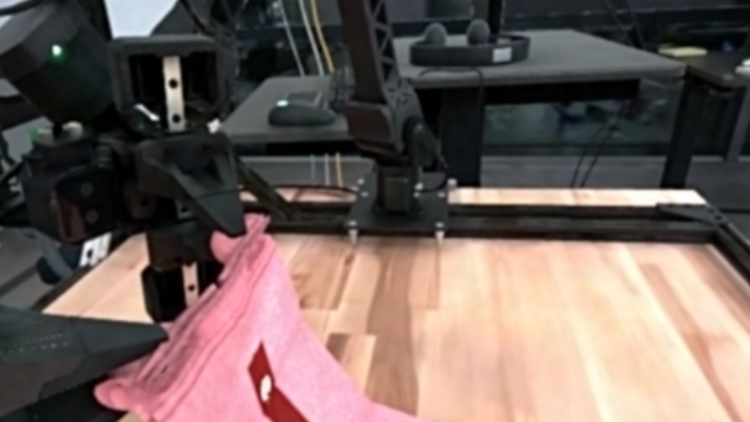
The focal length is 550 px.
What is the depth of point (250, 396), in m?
0.271
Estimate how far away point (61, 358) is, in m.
0.179
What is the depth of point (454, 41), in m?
1.290
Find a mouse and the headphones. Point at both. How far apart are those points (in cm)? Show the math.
Mouse: pixel (313, 112), depth ≈ 95.2 cm
Headphones: pixel (441, 56), depth ≈ 94.0 cm
Difference in the image plane ≈ 23.6 cm
Depth difference = 95.2 - 94.0 = 1.2 cm
Total distance = √(difference in the image plane² + depth difference²) = √(23.6² + 1.2²) = 23.6 cm
